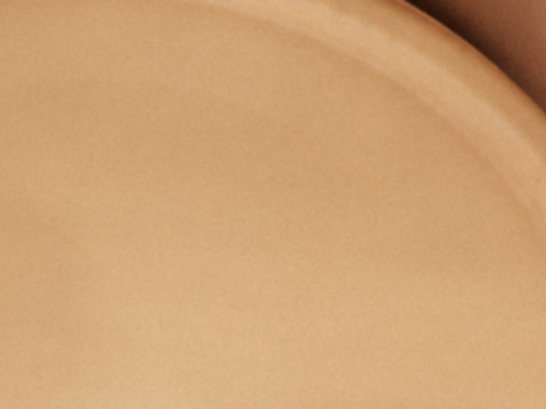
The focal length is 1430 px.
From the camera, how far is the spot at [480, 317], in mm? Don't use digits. one hundred four millimetres
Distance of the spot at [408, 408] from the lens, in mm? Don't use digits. one hundred nine millimetres
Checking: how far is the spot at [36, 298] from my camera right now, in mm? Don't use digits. one hundred five millimetres
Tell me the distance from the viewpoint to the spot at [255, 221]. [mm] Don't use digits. one hundred millimetres
